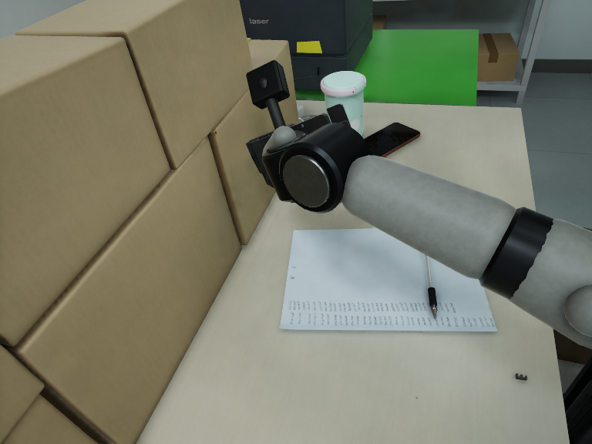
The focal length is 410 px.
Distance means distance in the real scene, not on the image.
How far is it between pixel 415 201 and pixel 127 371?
0.377m

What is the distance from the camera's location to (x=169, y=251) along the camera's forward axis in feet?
1.701

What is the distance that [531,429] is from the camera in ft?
1.511

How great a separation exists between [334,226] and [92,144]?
0.448 metres

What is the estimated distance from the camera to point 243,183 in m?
0.683

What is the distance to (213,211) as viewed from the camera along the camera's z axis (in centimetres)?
61.5

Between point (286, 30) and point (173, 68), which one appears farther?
point (286, 30)

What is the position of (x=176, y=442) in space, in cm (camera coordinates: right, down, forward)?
(-14.4, 26.4, 49.2)

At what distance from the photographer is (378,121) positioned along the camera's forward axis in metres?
1.001

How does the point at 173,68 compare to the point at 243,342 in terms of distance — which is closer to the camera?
the point at 173,68

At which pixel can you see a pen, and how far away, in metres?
[431,294], 0.596 metres

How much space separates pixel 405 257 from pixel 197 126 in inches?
14.94

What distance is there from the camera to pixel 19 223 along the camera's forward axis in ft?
1.069

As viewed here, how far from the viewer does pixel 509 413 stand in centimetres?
47.6

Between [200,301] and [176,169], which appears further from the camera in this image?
[200,301]

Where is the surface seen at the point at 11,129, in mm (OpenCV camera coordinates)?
(-214, -70, 308)

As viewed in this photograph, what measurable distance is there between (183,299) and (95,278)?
170 mm

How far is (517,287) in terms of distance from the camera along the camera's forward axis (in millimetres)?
268
